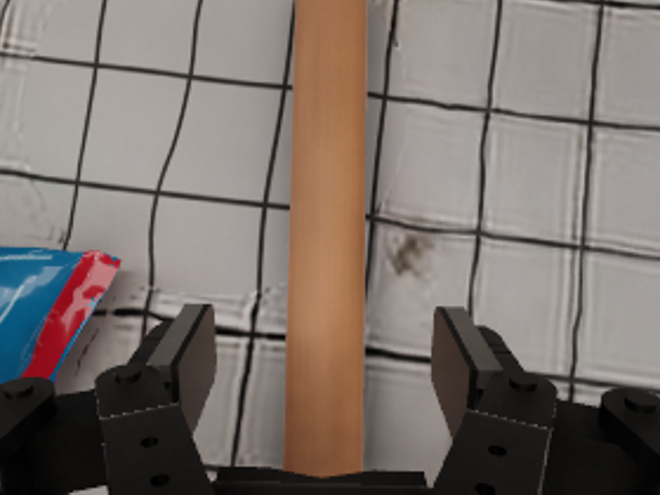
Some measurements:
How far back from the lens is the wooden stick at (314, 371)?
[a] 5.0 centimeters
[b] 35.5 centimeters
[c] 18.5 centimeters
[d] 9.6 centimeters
c
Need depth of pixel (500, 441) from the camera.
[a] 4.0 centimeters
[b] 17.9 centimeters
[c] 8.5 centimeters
c
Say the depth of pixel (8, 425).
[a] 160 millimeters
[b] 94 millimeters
b
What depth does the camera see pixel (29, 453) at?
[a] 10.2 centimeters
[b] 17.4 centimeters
a
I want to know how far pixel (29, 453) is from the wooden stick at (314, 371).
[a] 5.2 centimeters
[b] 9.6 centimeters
b
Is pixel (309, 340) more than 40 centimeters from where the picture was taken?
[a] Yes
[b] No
b
